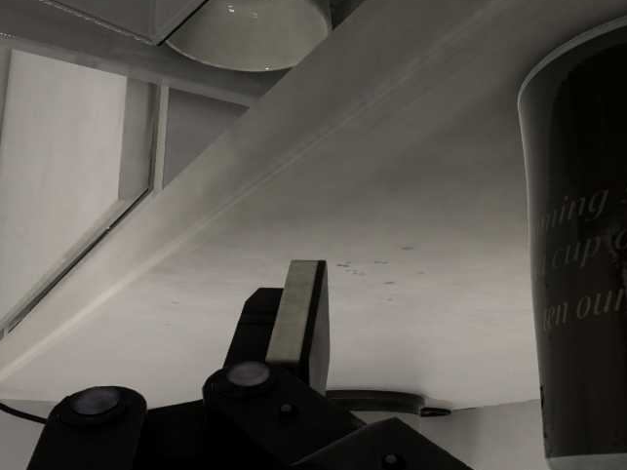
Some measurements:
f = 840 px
pixel (393, 358) distance from viewpoint (mm)	687
range to pixel (602, 424) (mm)	173
distance from camera to pixel (515, 292) (mm)	454
estimated 3D distance, pixel (350, 109) to pixel (515, 292) (mm)	240
